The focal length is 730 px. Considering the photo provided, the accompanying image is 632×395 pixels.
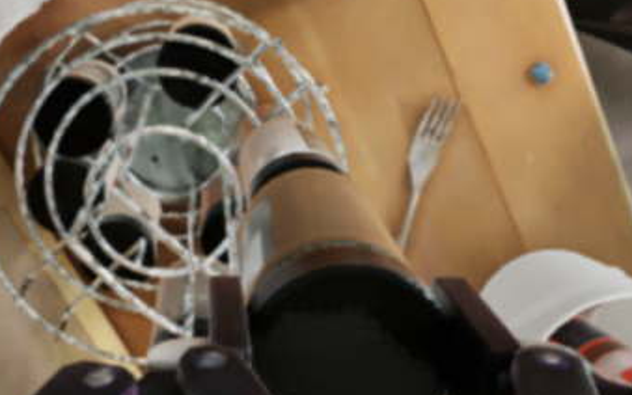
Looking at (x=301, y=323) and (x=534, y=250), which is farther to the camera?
(x=534, y=250)

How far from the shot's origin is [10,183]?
0.48 meters

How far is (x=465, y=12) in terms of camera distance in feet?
1.68

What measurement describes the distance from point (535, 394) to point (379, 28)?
1.364 feet

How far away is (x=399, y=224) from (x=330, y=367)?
1.324ft

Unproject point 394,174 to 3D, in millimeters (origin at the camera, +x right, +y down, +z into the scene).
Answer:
(55, -16, 540)

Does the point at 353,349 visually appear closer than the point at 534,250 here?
Yes

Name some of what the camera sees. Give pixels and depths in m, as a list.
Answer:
- silver fork (418, 166): 0.536 m
- wire spice rack (172, 161): 0.501 m

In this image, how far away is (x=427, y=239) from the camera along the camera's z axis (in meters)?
0.56

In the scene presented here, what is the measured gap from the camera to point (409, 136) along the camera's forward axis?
1.749ft

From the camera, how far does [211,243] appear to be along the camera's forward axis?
1.385ft

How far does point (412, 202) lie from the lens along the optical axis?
0.54 m

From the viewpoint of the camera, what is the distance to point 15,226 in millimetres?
464

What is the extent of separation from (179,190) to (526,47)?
0.840 ft

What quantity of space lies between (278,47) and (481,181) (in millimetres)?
264

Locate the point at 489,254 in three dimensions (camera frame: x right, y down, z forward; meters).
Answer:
(0.128, 0.043, 0.570)

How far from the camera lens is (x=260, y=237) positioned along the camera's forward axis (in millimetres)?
190
